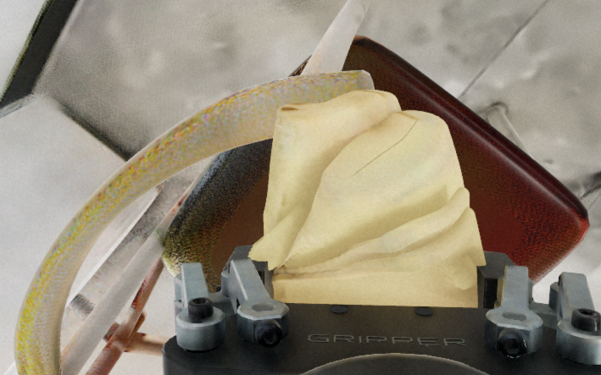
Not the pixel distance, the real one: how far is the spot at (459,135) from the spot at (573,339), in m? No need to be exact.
approx. 0.49 metres
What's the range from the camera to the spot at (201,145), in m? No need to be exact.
approx. 0.34 metres
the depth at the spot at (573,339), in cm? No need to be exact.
approx. 11 centimetres
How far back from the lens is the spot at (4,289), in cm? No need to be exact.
approx. 74 centimetres
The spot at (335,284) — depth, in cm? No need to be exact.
approx. 19 centimetres
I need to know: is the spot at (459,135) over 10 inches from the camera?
yep
